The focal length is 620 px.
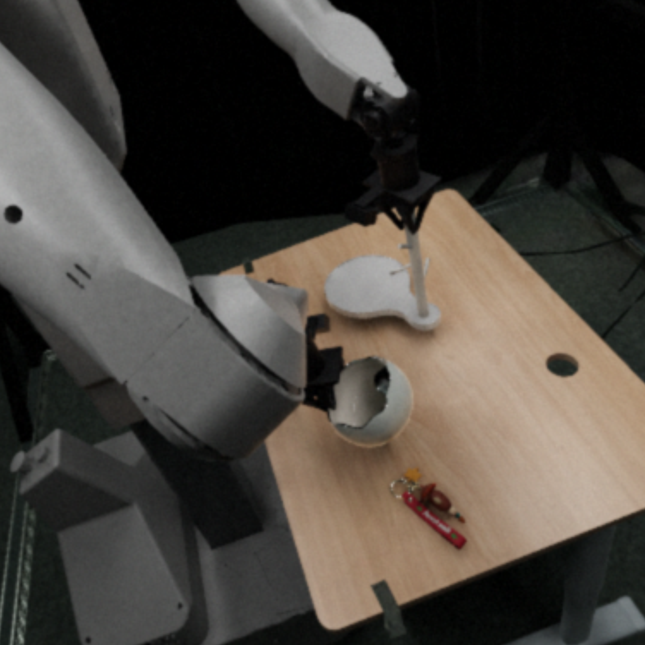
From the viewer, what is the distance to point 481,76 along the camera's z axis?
226.2 cm

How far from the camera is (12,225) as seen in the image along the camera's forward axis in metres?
0.334

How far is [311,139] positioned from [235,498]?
146.8 centimetres

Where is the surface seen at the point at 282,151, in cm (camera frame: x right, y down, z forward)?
(-15.9, -66.4, 234.7)

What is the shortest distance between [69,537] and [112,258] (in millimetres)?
1058

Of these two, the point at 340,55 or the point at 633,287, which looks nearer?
the point at 340,55

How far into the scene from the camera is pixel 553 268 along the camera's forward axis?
6.920 feet

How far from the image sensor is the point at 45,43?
1.933 ft

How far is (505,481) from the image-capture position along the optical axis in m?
0.977

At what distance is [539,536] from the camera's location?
918 mm

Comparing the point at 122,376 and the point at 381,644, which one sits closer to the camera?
the point at 122,376

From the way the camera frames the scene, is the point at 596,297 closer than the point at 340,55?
No

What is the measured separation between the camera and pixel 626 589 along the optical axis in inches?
57.74

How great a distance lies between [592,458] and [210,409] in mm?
770

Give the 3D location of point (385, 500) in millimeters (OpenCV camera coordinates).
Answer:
(90, 263, 989)

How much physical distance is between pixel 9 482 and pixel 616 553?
1674 millimetres

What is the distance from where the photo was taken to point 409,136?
89.9cm
